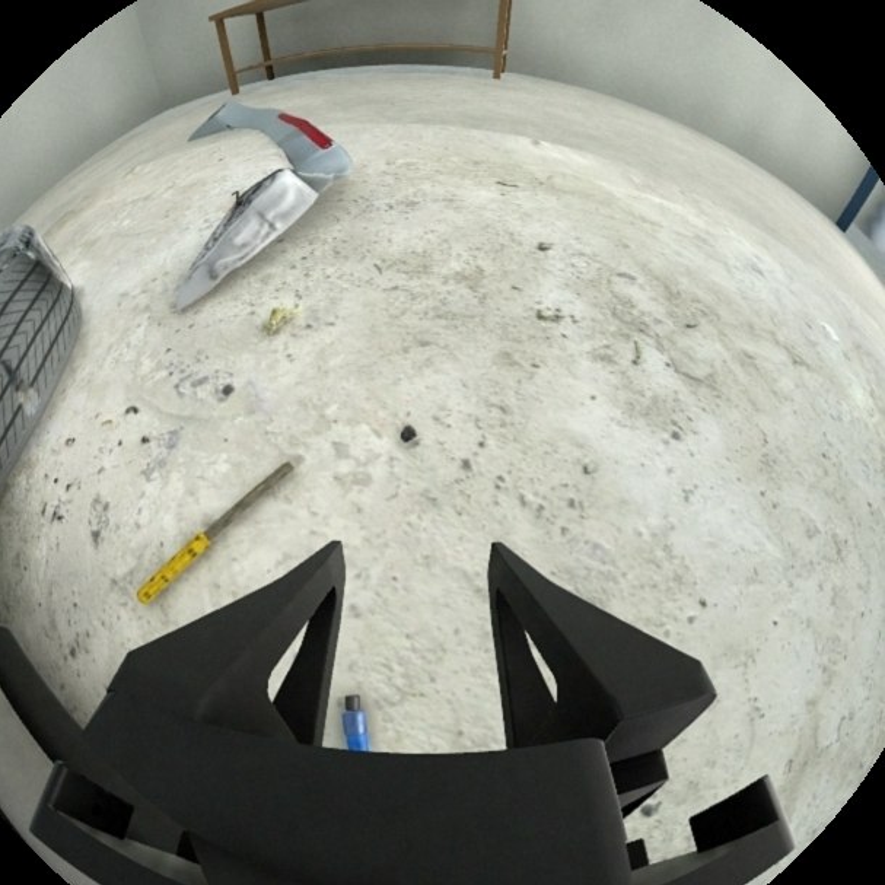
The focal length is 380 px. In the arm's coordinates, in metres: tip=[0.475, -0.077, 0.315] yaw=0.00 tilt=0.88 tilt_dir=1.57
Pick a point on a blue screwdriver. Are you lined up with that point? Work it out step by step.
Blue screwdriver: at (359, 726)
Where the gripper would land if lowered straight down: (418, 599)
Error right in the image ≈ -0.049 m
Error up in the image ≈ -0.120 m
Image right, in the arm's axes = (cos(yaw), sin(yaw)) = (cos(0.00), sin(0.00)) = (1.000, 0.000)
Image up, in the arm's axes = (-sin(yaw), cos(yaw)) = (0.000, 1.000)
Move = error right × image right + error up × image up = -0.049 × (1.000, 0.000) + (-0.120) × (0.000, 1.000) = (-0.049, -0.120) m
Target = tip + move = (0.475, -0.077) + (-0.049, -0.120) = (0.426, -0.197) m
Length of the move = √((-0.049)² + (-0.120)²) = 0.130 m
Lined up (within 0.02 m)? 0.130 ≥ 0.02, so no
